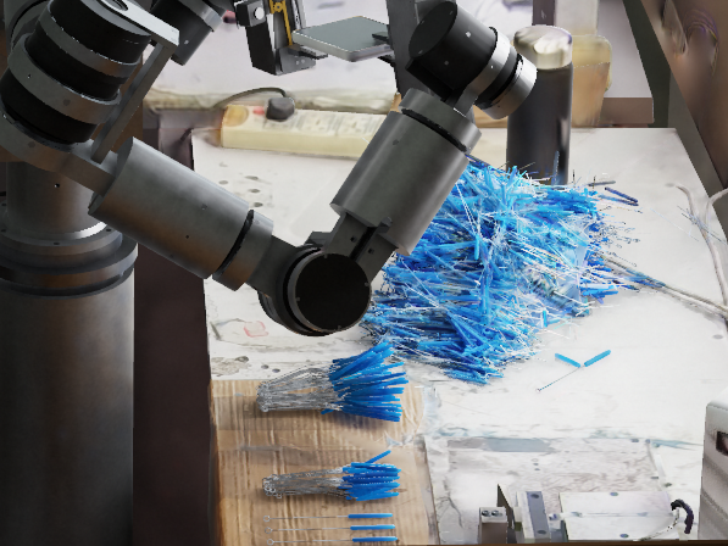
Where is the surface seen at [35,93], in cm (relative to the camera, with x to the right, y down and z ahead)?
(-29.2, -16.0, 379.7)

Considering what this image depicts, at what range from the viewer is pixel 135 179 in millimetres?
3847

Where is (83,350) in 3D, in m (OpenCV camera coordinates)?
(-0.285, 0.079, 4.345)

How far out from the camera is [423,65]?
12.729ft

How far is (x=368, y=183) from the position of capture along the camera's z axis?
385.3 centimetres

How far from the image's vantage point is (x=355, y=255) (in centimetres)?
387.7

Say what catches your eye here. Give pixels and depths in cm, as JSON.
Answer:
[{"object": "beige power strip", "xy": [324, 138], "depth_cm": 507.6}]

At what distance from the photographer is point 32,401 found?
4366 millimetres

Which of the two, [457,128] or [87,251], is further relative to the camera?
[87,251]

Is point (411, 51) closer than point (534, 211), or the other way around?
point (411, 51)

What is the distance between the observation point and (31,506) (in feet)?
14.506

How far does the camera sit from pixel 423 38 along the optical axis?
3886mm

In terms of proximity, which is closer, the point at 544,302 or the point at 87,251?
the point at 87,251

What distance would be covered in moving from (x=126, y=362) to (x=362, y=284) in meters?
0.585

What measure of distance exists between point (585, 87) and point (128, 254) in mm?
998

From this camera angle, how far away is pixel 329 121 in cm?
510.9

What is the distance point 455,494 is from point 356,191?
56.8 cm

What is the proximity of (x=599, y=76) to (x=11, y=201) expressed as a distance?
1.084 metres
